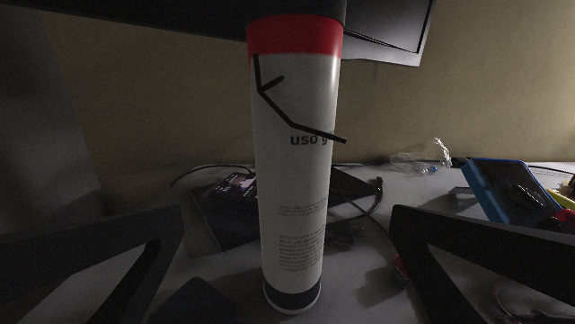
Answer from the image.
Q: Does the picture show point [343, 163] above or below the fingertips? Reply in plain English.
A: In the picture, point [343, 163] is above the fingertips.
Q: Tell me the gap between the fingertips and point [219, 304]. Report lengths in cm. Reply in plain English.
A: The Euclidean distance from the gripper fingertips to point [219, 304] is 10.6 centimetres.
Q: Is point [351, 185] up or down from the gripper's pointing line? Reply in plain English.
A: For pointing at point [351, 185], the required vertical shift in the end effector's frame is down.
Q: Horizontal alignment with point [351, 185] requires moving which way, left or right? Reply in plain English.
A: For alignment with point [351, 185], the direction of travel is right.
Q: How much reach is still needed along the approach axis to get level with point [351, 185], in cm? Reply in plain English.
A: The fingertips would draw even with point [351, 185] after a forward move of 23.9 centimetres.
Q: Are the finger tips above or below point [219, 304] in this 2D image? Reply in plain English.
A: The finger tips appear above point [219, 304] in the 2D image.
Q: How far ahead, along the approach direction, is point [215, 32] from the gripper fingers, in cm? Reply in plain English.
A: Along the tool axis, point [215, 32] sits beyond the tool tip by 7.7 centimetres.
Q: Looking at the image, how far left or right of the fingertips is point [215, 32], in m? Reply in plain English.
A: The lateral offset of point [215, 32] from the gripper fingertips is 0.049 metres left.
